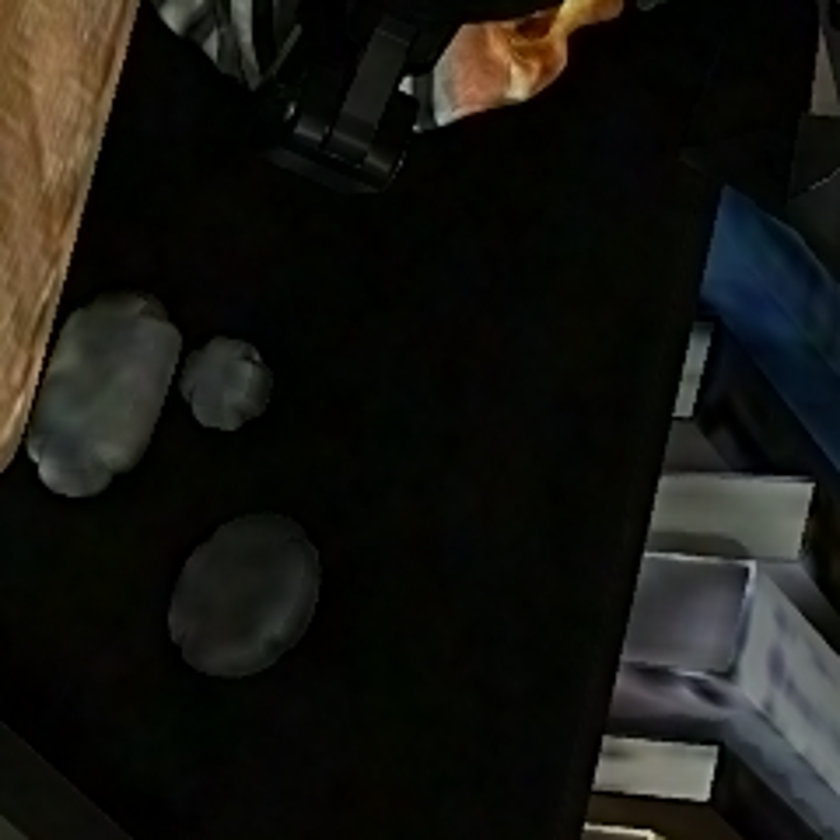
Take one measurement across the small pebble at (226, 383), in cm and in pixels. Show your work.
Actual size: about 2.1 cm
Endpoints: (201, 346), (250, 419)
Size in the image = sqrt((250 - 201)^2 + (419 - 346)^2) = 88 px
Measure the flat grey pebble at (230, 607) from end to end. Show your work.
Actual size: about 4.0 cm
Endpoints: (182, 649), (309, 542)
Size in the image = sqrt((309 - 182)^2 + (649 - 542)^2) = 166 px
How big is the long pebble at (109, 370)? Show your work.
Actual size: about 5.5 cm
Endpoints: (68, 496), (137, 290)
Size in the image = sqrt((137 - 68)^2 + (496 - 290)^2) = 217 px
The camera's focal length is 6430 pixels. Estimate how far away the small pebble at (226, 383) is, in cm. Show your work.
Depth = focal length * actual size / size in the image = 6430 * 2.1 / 88 = 153.4 cm
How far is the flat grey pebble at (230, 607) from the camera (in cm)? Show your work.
Depth = focal length * actual size / size in the image = 6430 * 4.0 / 166 = 154.9 cm
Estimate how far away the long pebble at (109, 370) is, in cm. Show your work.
Depth = focal length * actual size / size in the image = 6430 * 5.5 / 217 = 163.0 cm
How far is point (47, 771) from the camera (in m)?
1.256
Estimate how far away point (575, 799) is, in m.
1.499
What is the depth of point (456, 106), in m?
1.543
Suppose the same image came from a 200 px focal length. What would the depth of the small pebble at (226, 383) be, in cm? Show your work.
Depth = focal length * actual size / size in the image = 200 * 2.1 / 88 = 4.8 cm
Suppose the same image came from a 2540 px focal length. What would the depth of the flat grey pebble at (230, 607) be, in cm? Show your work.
Depth = focal length * actual size / size in the image = 2540 * 4.0 / 166 = 61.2 cm
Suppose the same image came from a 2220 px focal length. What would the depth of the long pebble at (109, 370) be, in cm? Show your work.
Depth = focal length * actual size / size in the image = 2220 * 5.5 / 217 = 56.3 cm
